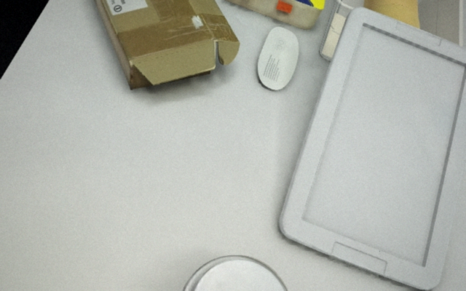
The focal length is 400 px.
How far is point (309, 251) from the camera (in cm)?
46.8
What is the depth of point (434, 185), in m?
0.501
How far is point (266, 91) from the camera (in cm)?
59.6
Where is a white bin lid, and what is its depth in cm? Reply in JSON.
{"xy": [369, 148], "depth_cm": 50.3}
